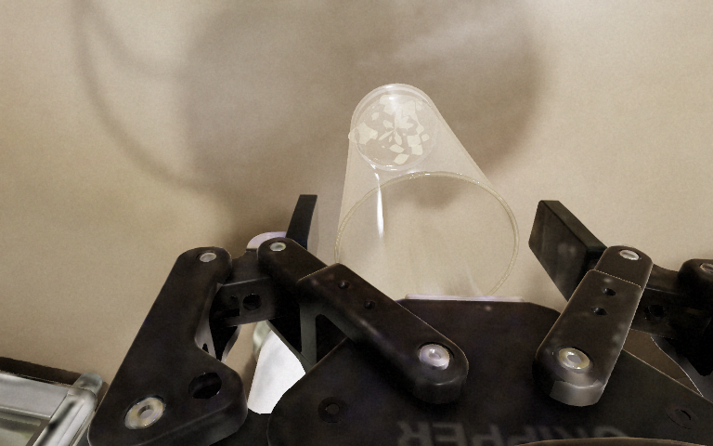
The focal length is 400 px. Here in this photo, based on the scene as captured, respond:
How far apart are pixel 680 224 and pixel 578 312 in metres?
0.342

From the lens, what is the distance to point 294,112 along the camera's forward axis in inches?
11.36

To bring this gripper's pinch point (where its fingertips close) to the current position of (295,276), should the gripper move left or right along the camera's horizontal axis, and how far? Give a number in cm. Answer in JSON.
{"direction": "left", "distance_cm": 4.3}

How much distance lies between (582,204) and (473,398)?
308mm

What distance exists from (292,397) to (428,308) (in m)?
0.037

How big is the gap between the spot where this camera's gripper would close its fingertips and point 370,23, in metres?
0.150

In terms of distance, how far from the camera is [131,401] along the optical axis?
0.222 ft

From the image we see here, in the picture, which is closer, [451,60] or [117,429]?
[117,429]

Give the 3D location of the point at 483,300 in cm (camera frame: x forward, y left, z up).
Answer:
(9.8, -3.1, -1.9)

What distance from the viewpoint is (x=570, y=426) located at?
0.068 metres

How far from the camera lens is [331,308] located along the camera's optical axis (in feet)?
0.280

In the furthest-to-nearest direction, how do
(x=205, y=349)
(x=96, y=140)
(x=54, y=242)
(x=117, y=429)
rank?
(x=54, y=242), (x=96, y=140), (x=205, y=349), (x=117, y=429)

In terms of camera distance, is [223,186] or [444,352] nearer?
[444,352]

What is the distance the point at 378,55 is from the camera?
0.268 metres

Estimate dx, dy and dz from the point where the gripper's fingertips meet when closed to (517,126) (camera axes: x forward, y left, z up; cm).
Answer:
(12.5, -9.1, 6.2)

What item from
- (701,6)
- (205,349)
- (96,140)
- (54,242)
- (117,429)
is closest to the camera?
(117,429)

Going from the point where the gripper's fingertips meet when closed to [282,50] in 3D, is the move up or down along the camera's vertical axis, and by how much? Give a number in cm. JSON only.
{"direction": "up", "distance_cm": 10.6}

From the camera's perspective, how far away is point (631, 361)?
8.1cm

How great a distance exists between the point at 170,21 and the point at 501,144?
0.799ft

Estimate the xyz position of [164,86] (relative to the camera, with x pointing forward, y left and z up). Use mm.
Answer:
(279, 134, 95)

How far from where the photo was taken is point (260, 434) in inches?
2.86

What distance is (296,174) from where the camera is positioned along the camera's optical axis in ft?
1.031

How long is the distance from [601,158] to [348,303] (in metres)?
0.300

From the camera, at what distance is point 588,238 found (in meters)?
0.126

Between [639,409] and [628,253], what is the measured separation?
54 millimetres

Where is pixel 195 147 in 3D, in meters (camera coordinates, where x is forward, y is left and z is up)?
(0.302, 0.122, 0.057)

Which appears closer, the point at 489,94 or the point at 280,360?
the point at 489,94
